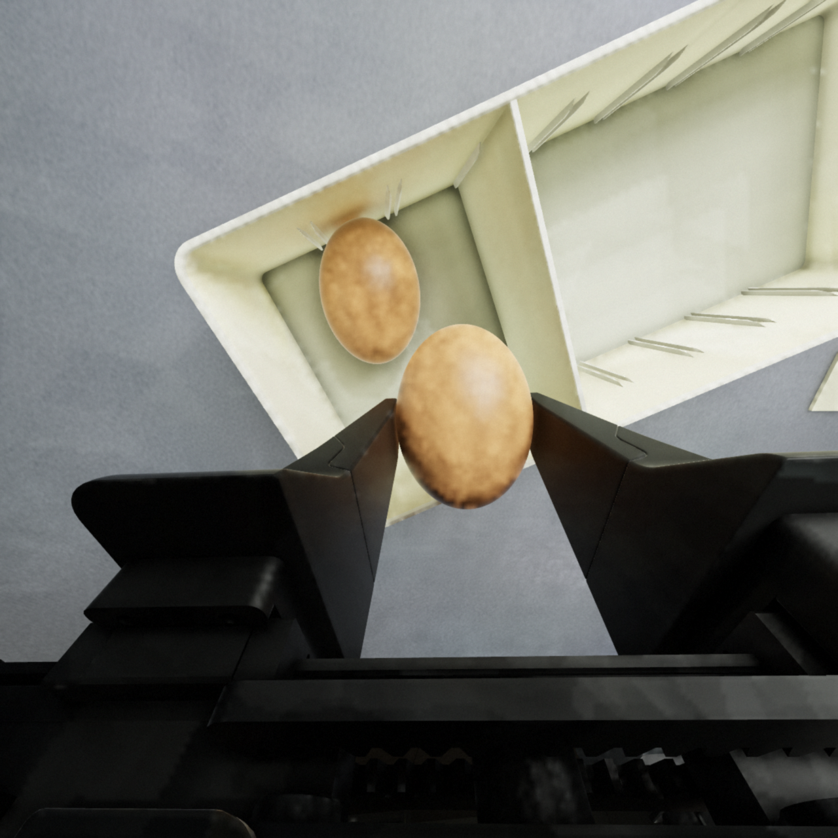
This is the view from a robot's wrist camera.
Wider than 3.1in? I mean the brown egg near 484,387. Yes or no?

No

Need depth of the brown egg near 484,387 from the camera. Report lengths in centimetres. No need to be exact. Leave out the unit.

8

